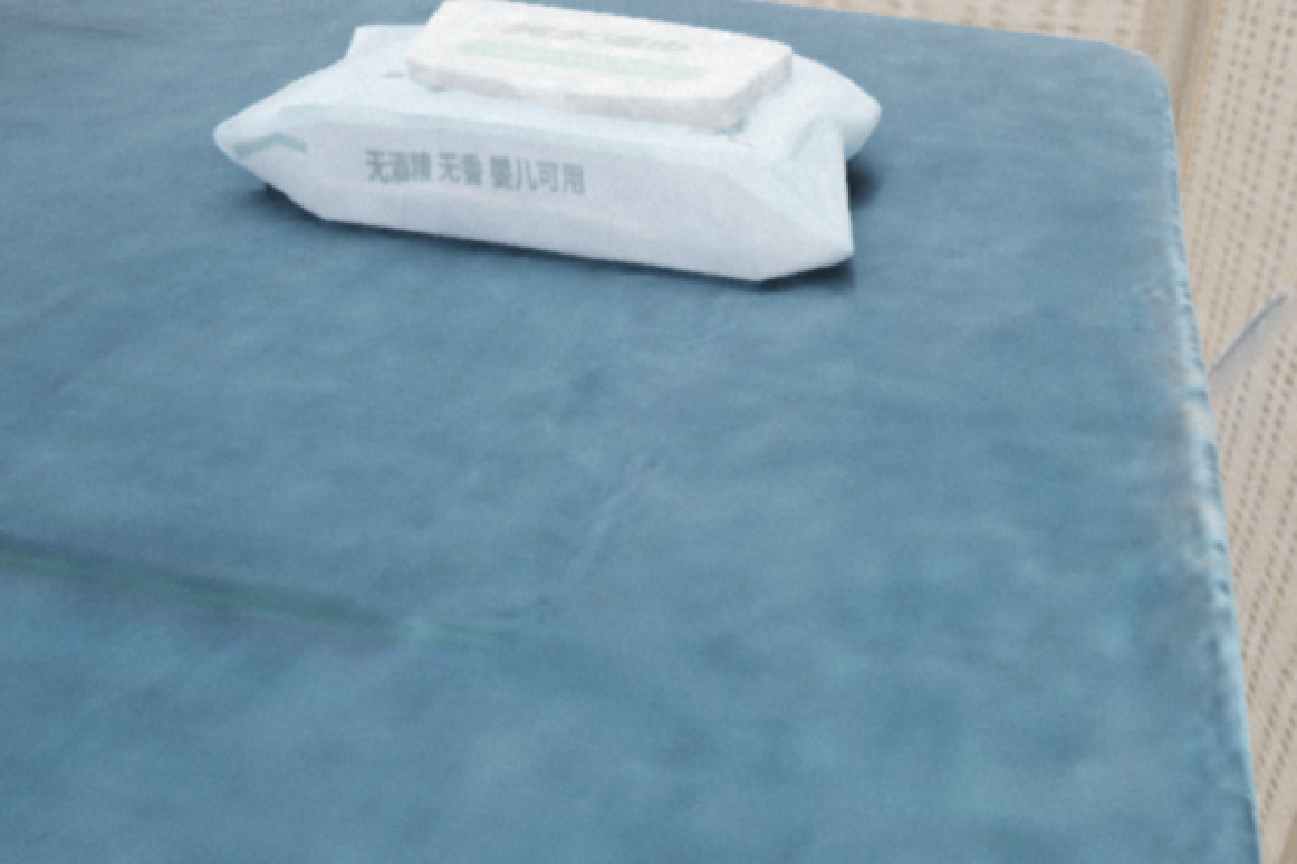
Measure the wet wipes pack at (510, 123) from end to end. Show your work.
Actual size ≈ 18.0 cm
Endpoints: (281, 90), (845, 171)
Size in the image = √((845 - 281)² + (171 - 90)²) = 570 px
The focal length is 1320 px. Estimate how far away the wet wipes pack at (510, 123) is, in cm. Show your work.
Distance = focal length · actual size / size in the image = 1320 · 18.0 / 570 = 41.7 cm
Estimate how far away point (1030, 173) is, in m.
0.488
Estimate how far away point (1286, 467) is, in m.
0.830
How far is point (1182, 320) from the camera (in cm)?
39.3
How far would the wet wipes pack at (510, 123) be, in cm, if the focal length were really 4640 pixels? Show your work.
Distance = focal length · actual size / size in the image = 4640 · 18.0 / 570 = 146.5 cm
